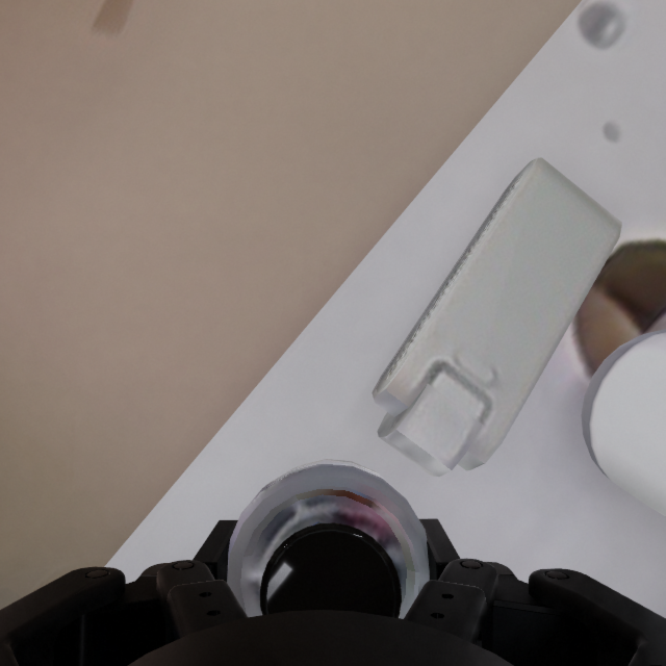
Q1. Camera distance of the white fan at (459, 370)?
A1. 6.9 in

Q2. Find the depth of pixel (195, 16).
A2. 10.6 in

Q3. Depth check: which is nearer the camera, pixel (503, 610) or pixel (199, 463)?
A3. pixel (503, 610)

